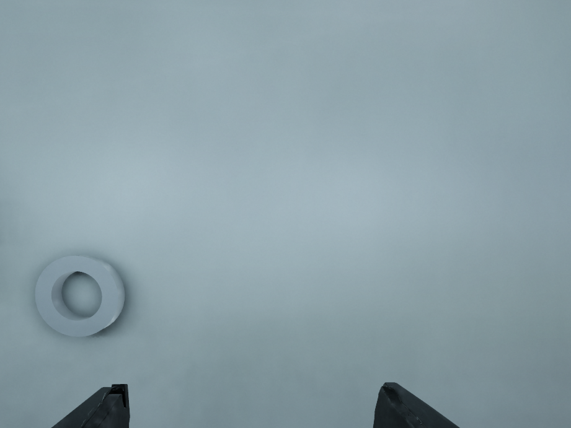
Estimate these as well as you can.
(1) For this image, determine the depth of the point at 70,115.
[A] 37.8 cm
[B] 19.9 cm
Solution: A
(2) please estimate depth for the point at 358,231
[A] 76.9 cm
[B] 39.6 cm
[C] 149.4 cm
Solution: B
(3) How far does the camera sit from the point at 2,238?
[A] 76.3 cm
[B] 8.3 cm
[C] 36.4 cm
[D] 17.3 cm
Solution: C
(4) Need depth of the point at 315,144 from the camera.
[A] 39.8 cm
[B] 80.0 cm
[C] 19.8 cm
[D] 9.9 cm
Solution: A
